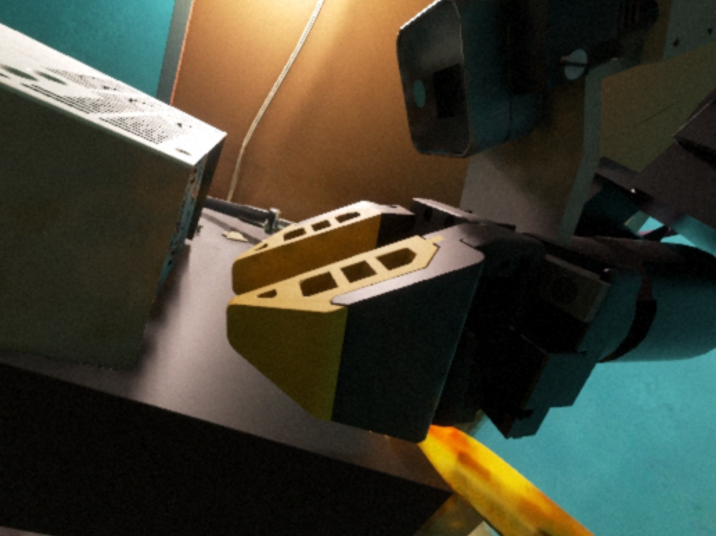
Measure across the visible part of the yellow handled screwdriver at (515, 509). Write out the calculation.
Real size: about 2.5 cm
Edge pixels: (495, 531), (537, 487)
Size in the image = sqrt((537 - 495)^2 + (531 - 487)^2) = 61 px
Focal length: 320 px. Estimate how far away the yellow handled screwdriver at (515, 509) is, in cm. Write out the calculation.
Depth = focal length * real size / size in the image = 320 * 2.5 / 61 = 13.1 cm
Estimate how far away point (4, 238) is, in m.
0.096
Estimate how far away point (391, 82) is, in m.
0.485
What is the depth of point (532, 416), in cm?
9.9
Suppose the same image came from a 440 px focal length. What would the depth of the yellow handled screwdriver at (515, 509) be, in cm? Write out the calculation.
Depth = focal length * real size / size in the image = 440 * 2.5 / 61 = 18.0 cm
